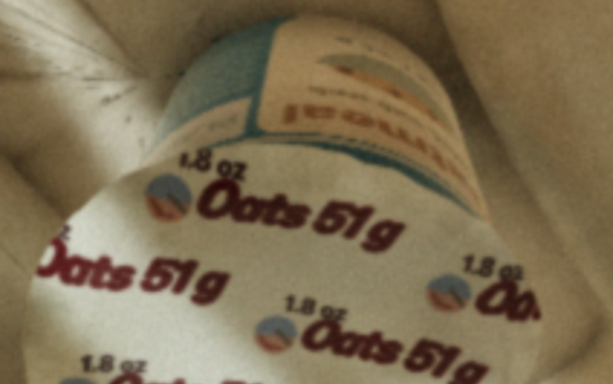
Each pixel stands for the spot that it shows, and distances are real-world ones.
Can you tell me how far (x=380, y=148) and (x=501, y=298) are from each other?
1.39 inches

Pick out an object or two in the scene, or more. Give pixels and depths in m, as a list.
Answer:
- cup [270,215]: 0.202 m

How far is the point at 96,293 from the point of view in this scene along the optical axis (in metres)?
0.212

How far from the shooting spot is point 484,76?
262 millimetres

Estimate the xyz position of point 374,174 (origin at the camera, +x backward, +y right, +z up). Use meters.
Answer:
(-0.197, 0.012, 0.003)

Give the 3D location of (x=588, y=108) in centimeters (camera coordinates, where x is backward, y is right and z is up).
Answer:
(-20.6, 5.0, 1.5)

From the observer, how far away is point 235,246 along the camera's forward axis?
20.8 centimetres

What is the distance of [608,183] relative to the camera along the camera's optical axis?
0.211 metres

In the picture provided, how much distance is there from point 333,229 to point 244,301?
0.025m

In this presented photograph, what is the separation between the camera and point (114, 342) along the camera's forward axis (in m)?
0.220

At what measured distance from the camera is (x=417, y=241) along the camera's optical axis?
0.203 meters

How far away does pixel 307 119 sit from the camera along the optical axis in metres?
0.220

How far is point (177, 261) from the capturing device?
209 millimetres

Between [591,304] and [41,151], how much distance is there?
0.494 ft
